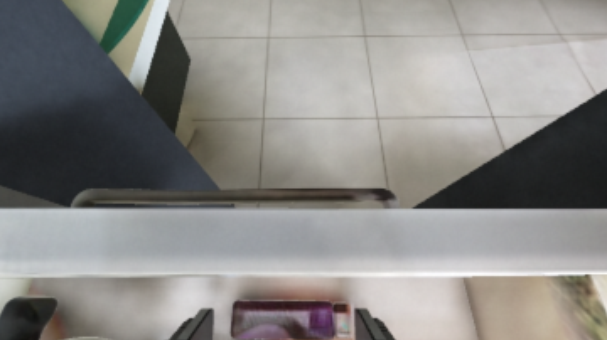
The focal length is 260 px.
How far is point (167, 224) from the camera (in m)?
0.080
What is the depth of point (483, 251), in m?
0.075
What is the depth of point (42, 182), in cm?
19.2
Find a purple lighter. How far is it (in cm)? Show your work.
Location: (275, 320)
Edge pixels: (231, 318), (352, 321)
Size in the image = √((352 − 231)² + (321 − 318)²) = 121 px
Real size ≈ 7.7 cm
Distance = focal length × real size / size in the image = 260 × 7.7 / 121 = 16.5 cm
